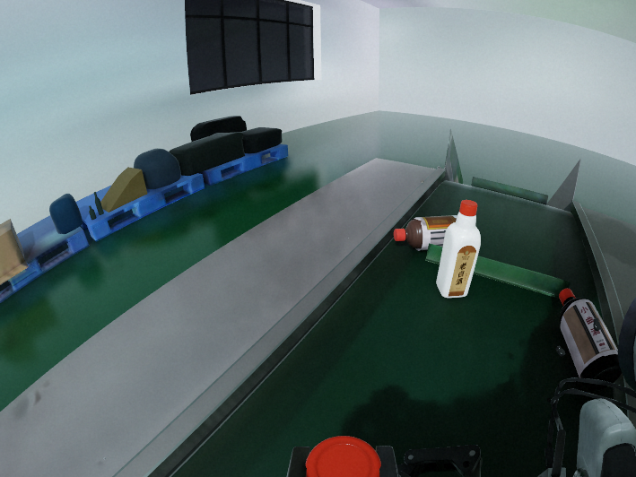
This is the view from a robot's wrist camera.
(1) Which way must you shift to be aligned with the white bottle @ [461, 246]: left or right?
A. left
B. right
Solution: B.
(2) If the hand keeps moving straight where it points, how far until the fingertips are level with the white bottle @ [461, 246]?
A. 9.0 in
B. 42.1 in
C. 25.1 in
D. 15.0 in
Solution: D.
